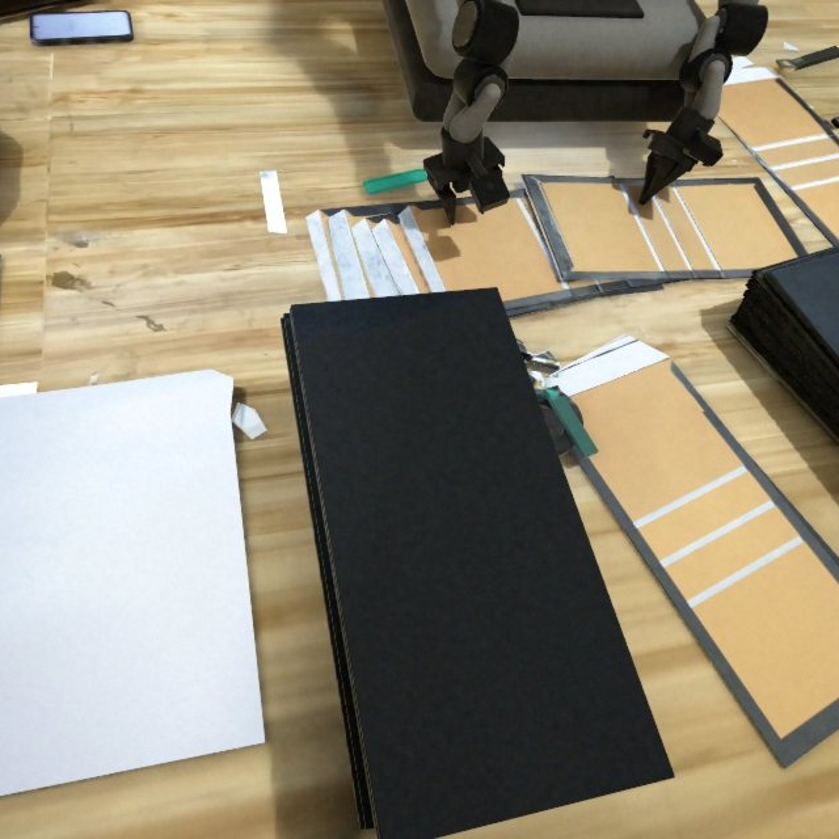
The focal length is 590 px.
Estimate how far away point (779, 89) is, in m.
1.21
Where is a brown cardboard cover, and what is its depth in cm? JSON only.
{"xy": [787, 148], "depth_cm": 112.4}
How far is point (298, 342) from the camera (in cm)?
58.2
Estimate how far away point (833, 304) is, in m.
0.78
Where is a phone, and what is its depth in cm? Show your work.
Pixel: (51, 29)
Edges: (29, 30), (132, 25)
Span in pixels = √((132 − 29)² + (30 − 25)²) = 103 px
Actual span ≈ 17.5 cm
Depth = focal length × actual span ÷ span in pixels = 590 × 17.5 ÷ 103 = 100.2 cm
